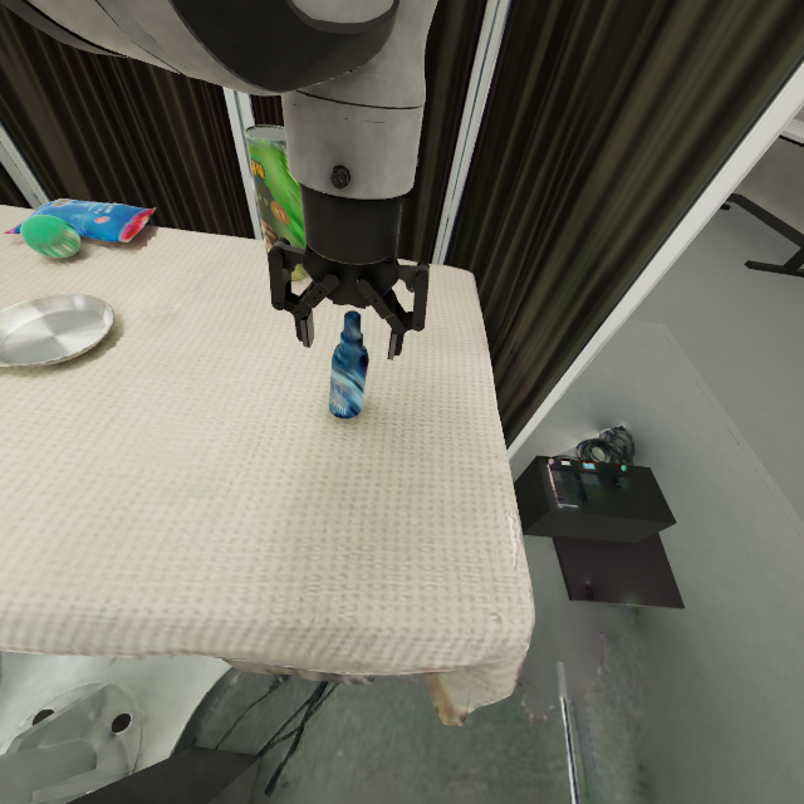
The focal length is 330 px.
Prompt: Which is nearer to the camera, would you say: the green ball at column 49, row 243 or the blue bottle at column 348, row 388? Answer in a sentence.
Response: When the green ball at column 49, row 243 and the blue bottle at column 348, row 388 are compared by distance to the camera, the closer is the blue bottle.

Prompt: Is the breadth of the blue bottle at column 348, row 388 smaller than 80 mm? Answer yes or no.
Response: yes

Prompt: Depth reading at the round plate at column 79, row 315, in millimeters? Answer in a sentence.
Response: The round plate at column 79, row 315 is at a depth of 468 mm.

